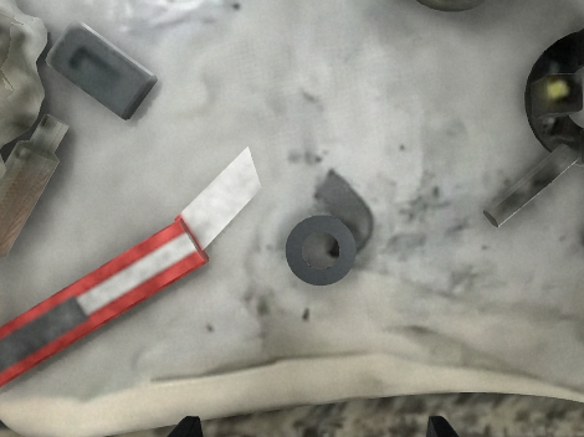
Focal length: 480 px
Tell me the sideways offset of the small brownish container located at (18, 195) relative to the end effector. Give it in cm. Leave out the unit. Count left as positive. 11.2
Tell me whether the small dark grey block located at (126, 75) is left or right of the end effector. left
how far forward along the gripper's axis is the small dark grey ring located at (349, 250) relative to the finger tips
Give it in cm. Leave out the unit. 7.9
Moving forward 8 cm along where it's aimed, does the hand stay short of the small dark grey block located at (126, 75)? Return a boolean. true
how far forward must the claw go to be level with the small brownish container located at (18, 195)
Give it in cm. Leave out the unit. 8.8
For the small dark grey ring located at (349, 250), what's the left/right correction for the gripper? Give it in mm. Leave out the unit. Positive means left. -10
